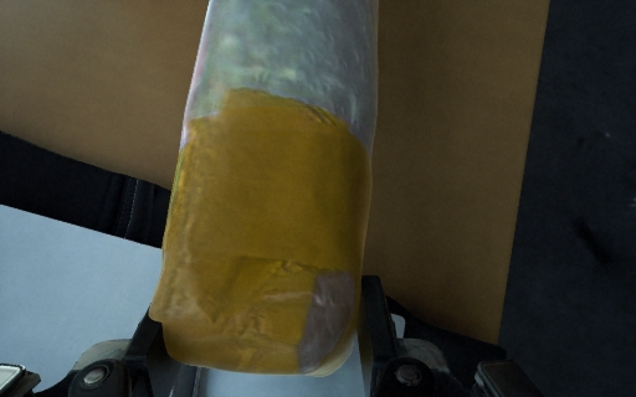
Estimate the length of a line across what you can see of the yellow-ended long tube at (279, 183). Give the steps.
Actual size ≈ 6.4 cm
Edges: (175, 172), (371, 193)
Size in pixels = sqrt((371 - 175)^2 + (193 - 172)^2) = 197 px
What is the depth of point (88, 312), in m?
0.195
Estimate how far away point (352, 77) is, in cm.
14.7
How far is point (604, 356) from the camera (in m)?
0.914
